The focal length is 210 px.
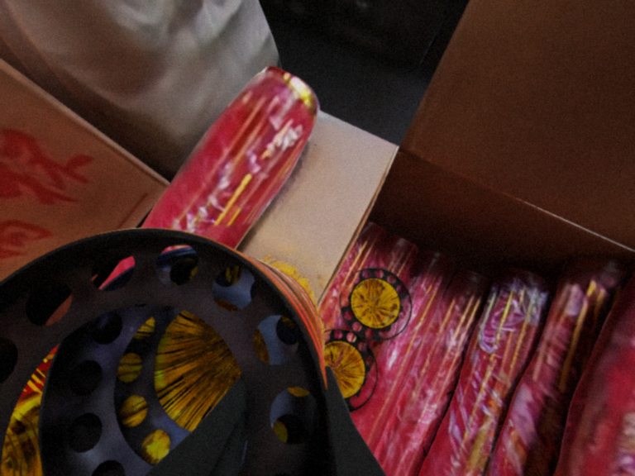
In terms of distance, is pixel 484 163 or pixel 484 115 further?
pixel 484 163

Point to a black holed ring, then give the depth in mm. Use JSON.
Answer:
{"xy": [61, 278], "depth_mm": 101}

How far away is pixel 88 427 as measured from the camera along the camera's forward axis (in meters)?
0.142

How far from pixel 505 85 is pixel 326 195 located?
0.273m

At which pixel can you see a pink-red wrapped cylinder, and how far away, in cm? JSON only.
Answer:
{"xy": [254, 142], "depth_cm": 26.6}

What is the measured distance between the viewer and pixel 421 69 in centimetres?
132.3

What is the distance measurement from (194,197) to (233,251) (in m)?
0.200

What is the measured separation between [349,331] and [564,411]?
33.3cm

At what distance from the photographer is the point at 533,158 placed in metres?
0.306

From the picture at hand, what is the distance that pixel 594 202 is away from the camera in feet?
1.004

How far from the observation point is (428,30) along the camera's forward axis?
114.6cm

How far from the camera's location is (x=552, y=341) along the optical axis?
344 mm

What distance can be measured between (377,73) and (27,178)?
5.264 feet

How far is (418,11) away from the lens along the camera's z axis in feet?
3.597

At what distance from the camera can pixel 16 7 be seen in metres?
0.187

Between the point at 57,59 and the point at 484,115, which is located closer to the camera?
the point at 57,59

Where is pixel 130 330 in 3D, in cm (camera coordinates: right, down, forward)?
(-12.4, 6.1, 14.2)

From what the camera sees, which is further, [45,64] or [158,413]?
[45,64]

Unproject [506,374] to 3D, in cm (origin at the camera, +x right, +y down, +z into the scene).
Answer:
(33.0, 23.9, 37.4)
